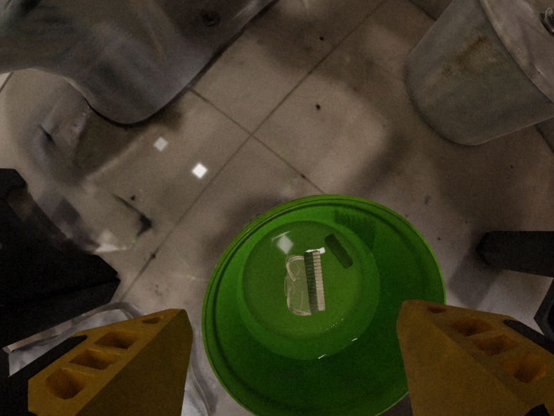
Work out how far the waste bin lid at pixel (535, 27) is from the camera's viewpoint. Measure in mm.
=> 183 mm.
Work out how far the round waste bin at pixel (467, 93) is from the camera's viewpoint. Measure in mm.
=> 291 mm.
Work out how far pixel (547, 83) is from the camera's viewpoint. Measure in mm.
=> 183 mm.
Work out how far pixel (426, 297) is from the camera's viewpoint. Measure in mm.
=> 222 mm.
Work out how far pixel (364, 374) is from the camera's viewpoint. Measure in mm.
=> 249 mm.
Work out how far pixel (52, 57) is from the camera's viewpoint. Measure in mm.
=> 184 mm.
